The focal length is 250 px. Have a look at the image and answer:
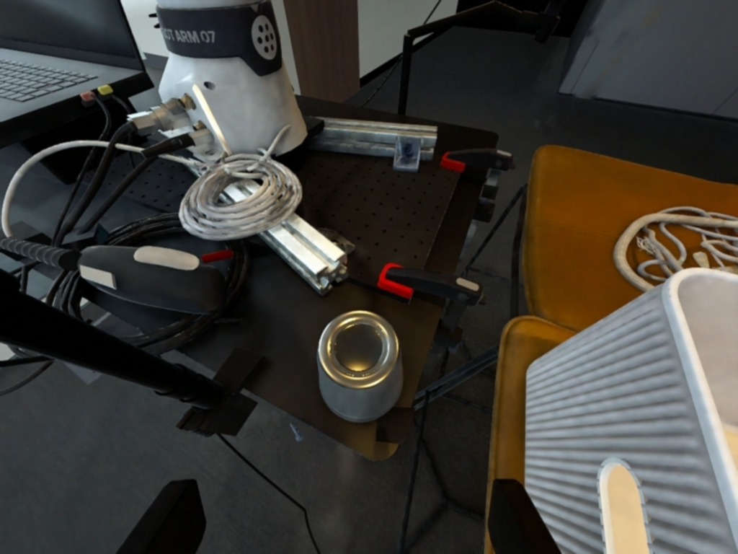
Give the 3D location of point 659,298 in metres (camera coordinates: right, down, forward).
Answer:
(0.145, 0.011, 0.126)

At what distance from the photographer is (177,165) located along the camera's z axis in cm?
42.4

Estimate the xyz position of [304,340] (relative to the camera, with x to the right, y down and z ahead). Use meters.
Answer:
(-0.065, 0.064, 0.254)

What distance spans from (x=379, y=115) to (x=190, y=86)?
0.38m

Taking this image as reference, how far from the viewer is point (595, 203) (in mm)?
455

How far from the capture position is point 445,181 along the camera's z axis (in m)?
0.40

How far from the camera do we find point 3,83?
373 mm

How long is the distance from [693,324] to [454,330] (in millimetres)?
186

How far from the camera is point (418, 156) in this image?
403mm

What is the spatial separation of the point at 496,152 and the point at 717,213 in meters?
0.41

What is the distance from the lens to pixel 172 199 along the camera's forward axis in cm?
37.0

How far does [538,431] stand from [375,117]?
606mm

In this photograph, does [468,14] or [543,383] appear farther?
[468,14]

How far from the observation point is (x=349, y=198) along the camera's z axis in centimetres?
37.2

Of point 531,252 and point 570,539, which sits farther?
point 531,252

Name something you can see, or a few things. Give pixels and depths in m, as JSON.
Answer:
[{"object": "white rope", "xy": [626, 271], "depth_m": 0.352}, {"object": "brown leather chair", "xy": [582, 237], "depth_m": 0.411}, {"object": "metal cup", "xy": [368, 381], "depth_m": 0.161}]

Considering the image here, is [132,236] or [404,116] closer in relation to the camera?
[132,236]

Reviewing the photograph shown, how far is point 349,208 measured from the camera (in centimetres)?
35.8
